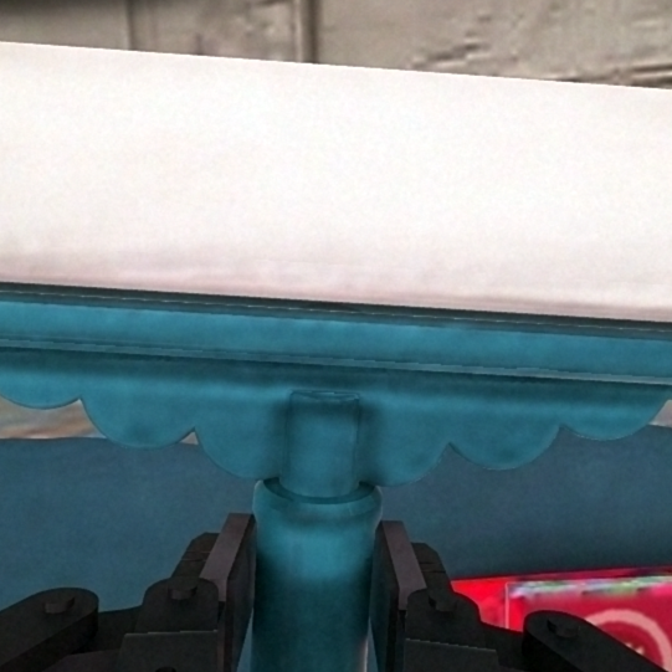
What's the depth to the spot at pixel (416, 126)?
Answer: 10.3cm
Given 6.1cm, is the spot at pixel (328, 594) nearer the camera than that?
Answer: No
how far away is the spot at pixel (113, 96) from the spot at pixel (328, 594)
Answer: 9.8cm
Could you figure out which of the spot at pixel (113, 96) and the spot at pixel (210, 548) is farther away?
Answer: The spot at pixel (210, 548)
